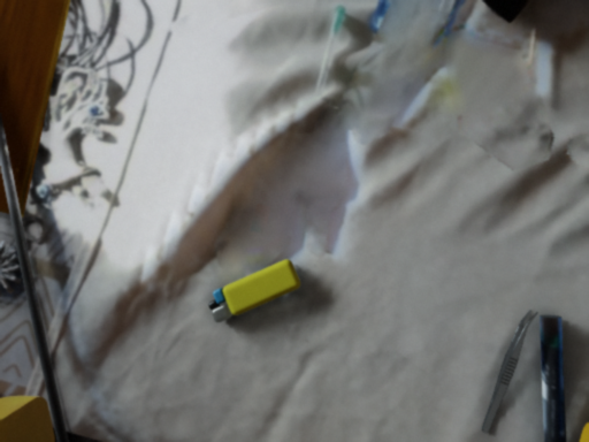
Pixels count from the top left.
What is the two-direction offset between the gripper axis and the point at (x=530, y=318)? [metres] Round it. right 0.14 and down 0.12
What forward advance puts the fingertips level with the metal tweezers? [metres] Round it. 0.20
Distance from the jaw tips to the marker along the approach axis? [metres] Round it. 0.20
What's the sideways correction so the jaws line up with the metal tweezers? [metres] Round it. right 0.12
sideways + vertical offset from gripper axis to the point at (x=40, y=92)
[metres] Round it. left 0.19 and up 0.01
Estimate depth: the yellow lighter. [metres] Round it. 0.34
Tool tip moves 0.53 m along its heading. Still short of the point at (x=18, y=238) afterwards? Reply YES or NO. NO
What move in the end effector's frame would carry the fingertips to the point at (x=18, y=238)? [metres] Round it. left 0.19, down 0.08 and forward 0.23
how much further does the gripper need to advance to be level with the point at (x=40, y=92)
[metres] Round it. 0.28
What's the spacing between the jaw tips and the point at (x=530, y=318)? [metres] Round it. 0.29
